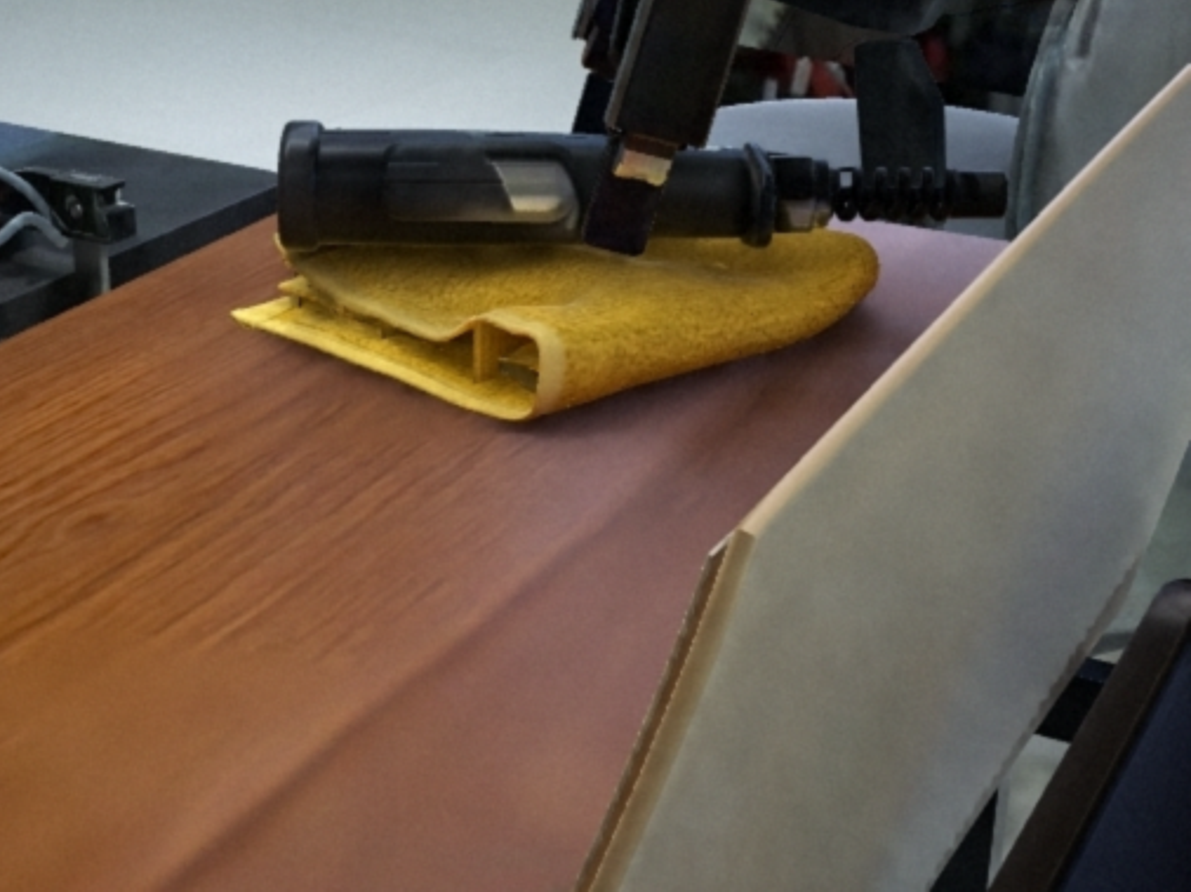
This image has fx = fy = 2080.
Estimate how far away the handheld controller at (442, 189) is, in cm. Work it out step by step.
Physical size ≈ 4.1 cm
Opposite edges: (442, 129), (442, 246)
Apparent size = 246 - 129 = 117 px
Distance = focal length · physical size / apparent size = 2080 · 4.1 / 117 = 72.9 cm
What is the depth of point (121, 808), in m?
0.456
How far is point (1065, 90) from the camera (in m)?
1.330
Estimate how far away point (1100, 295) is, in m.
0.436
